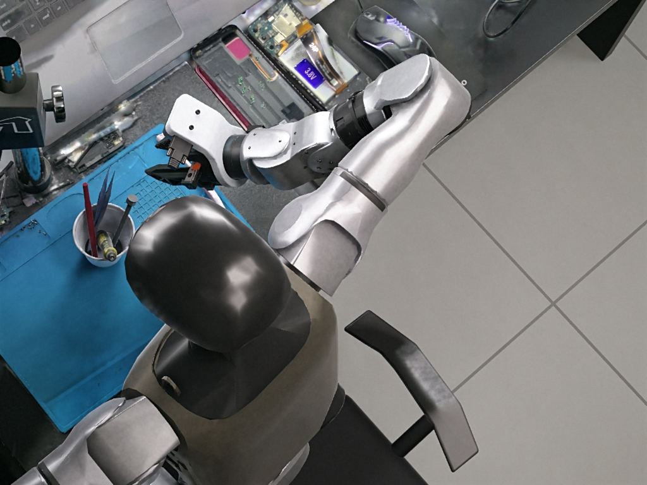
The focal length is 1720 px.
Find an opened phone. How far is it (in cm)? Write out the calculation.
Location: (294, 29)
Opposite edges: (288, 75), (328, 35)
Size in the image = sqrt((328 - 288)**2 + (75 - 35)**2) = 57 px
Actual size ~ 7.3 cm
Depth = focal length * actual size / size in the image = 1720 * 7.3 / 57 = 220.3 cm
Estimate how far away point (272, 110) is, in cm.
210.8
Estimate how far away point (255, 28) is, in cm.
213.5
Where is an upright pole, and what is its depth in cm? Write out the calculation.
Location: (33, 177)
Opposite edges: (13, 172), (51, 168)
Size in the image = sqrt((51 - 13)**2 + (172 - 168)**2) = 38 px
Actual size ~ 4.3 cm
Depth = focal length * actual size / size in the image = 1720 * 4.3 / 38 = 194.6 cm
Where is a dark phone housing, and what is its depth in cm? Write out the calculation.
Location: (225, 50)
Opposite edges: (231, 102), (272, 63)
Size in the image = sqrt((272 - 231)**2 + (102 - 63)**2) = 57 px
Actual size ~ 7.2 cm
Depth = focal length * actual size / size in the image = 1720 * 7.2 / 57 = 217.3 cm
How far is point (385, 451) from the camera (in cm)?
227.3
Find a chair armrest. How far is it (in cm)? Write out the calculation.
Location: (421, 379)
Opposite edges: (362, 313), (471, 457)
Size in the image = sqrt((471 - 362)**2 + (457 - 313)**2) = 181 px
Actual size ~ 23.9 cm
Depth = focal length * actual size / size in the image = 1720 * 23.9 / 181 = 227.1 cm
